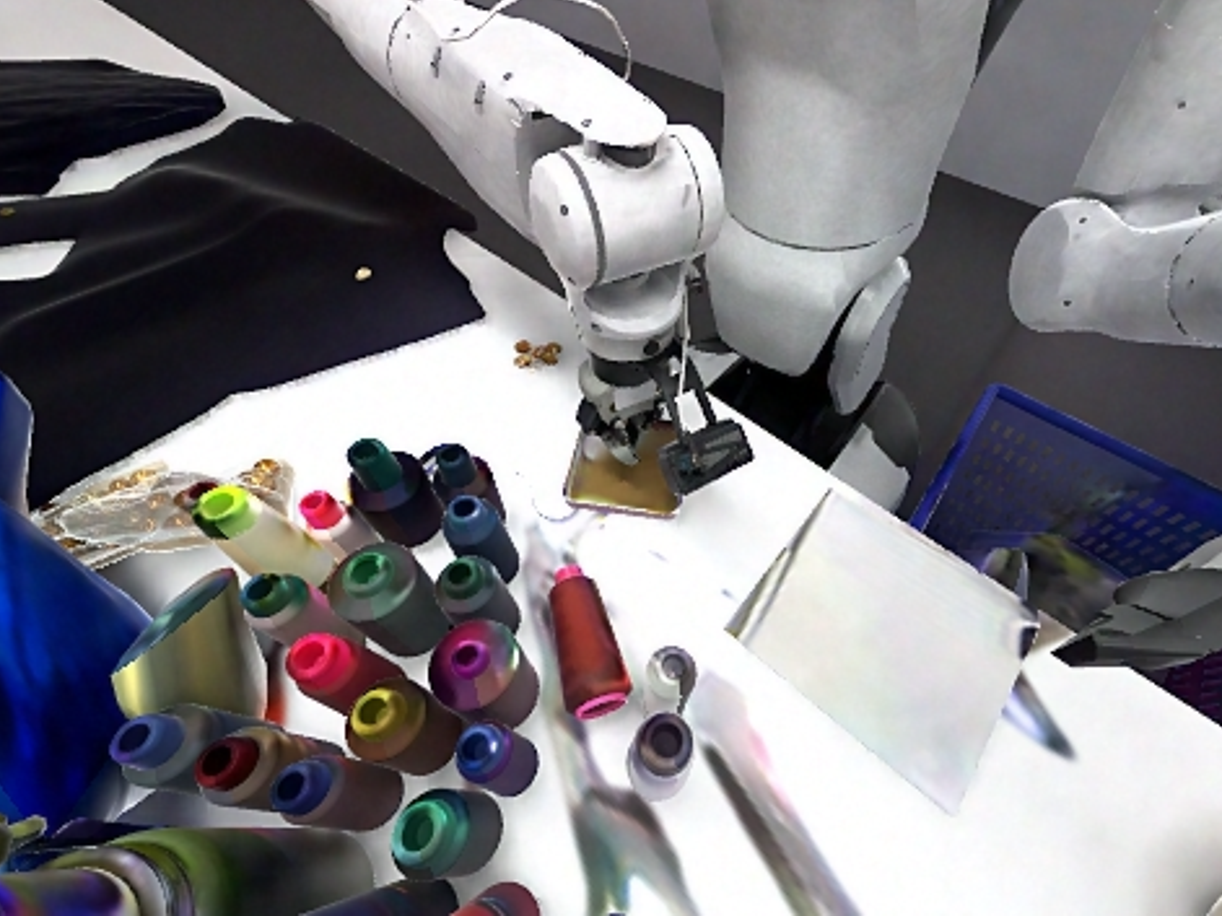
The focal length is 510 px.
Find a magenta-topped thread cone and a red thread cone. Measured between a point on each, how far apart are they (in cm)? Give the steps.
Magenta-topped thread cone: at (470, 655), depth ≈ 32.4 cm
Red thread cone: at (587, 673), depth ≈ 36.4 cm
Difference in the image plane ≈ 7.4 cm
Depth difference = 36.4 - 32.4 = 4.0 cm
Straight-line distance = √(difference in the image plane² + depth difference²) = √(7.4² + 4.0²) = 8.4 cm
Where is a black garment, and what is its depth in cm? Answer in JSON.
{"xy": [343, 255], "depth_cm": 67.6}
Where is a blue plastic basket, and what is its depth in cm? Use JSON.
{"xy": [1158, 486], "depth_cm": 98.8}
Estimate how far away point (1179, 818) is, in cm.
37.2
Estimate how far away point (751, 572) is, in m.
0.469
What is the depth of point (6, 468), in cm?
32.7
